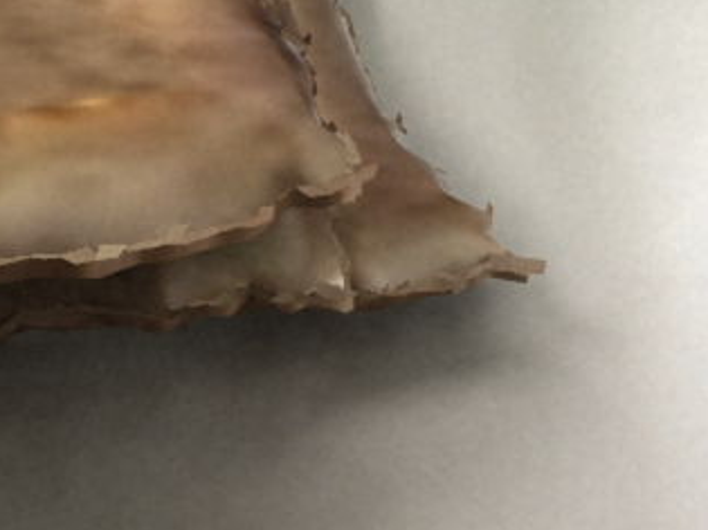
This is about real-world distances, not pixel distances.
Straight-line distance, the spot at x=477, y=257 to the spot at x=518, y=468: 25 mm.
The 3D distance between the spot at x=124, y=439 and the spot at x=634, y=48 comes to 103 mm.
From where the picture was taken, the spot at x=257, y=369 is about 121 mm away.
